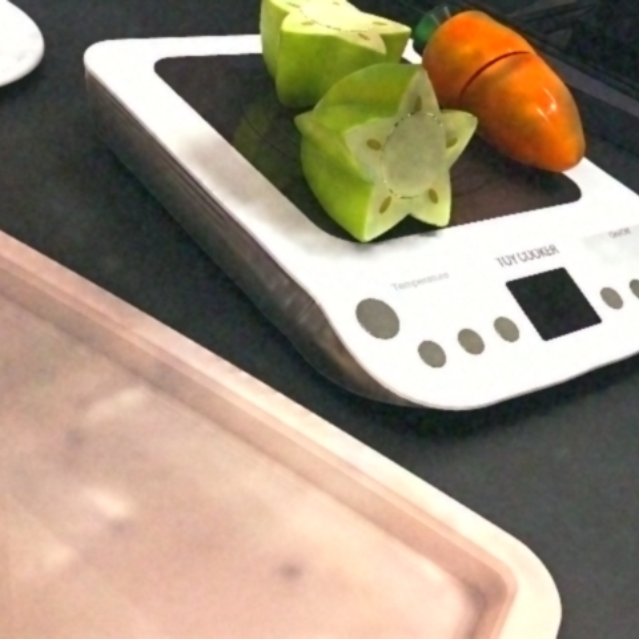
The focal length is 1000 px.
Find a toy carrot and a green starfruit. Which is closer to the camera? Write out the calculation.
Toy carrot: pixel (439, 33), depth ≈ 34.6 cm
Green starfruit: pixel (354, 152), depth ≈ 25.7 cm
Compare the depths: 25.7 < 34.6
Closer to the camera: green starfruit
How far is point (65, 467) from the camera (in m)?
0.23
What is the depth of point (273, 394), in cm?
24.9
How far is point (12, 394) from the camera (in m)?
0.24
